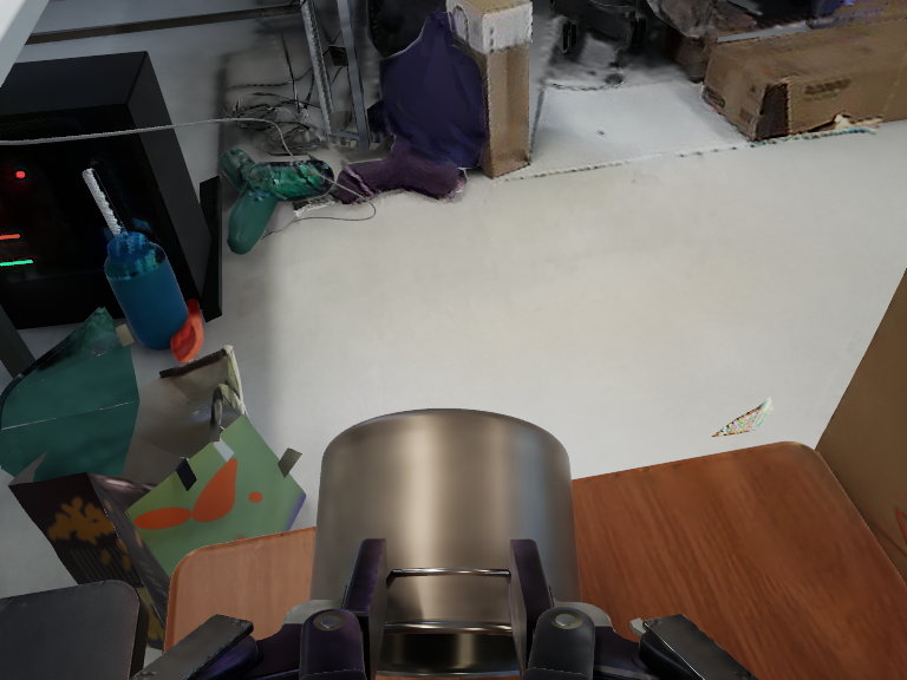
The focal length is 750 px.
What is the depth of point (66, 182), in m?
1.44
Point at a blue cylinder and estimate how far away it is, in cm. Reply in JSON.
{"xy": [156, 308], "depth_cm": 153.2}
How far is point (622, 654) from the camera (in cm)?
15.1
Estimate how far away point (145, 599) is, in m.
1.04
